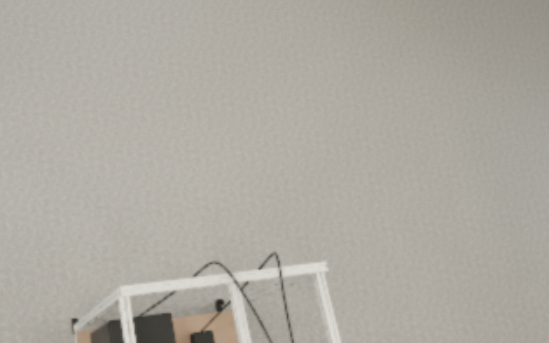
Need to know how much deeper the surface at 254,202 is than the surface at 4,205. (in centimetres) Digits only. 34
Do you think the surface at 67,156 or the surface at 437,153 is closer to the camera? surface at 67,156
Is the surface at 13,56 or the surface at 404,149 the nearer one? surface at 13,56
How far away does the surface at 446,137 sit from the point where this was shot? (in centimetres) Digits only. 274
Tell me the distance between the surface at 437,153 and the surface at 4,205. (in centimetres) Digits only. 155
